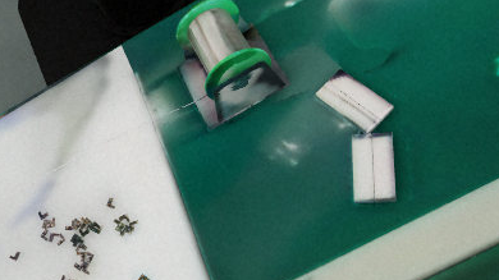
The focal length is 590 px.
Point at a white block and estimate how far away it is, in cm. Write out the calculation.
Location: (347, 105)
Edge pixels: (327, 81), (381, 121)
Apparent size = sqrt((381 - 327)^2 + (121 - 81)^2) = 67 px
True size: about 6.6 cm
Depth = focal length * true size / apparent size = 590 * 6.6 / 67 = 58.1 cm
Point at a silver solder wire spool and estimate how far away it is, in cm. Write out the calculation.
Location: (211, 59)
Edge pixels: (192, 6), (250, 107)
Apparent size = sqrt((250 - 192)^2 + (107 - 6)^2) = 116 px
True size: about 11.4 cm
Depth = focal length * true size / apparent size = 590 * 11.4 / 116 = 58.0 cm
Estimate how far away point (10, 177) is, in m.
0.67
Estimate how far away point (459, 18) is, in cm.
57.1
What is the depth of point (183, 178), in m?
0.60
